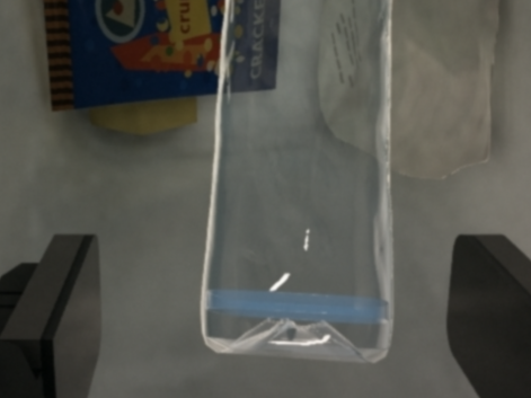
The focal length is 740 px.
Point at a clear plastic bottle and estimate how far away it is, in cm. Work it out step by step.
Location: (312, 53)
Opposite edges: (218, 85), (390, 85)
Apparent size = 390 − 218 = 172 px
Actual size ≈ 5.2 cm
Distance = focal length × actual size / apparent size = 740 × 5.2 / 172 = 22.4 cm
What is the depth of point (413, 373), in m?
0.231
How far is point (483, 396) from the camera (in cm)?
11.4
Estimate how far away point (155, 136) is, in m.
0.371
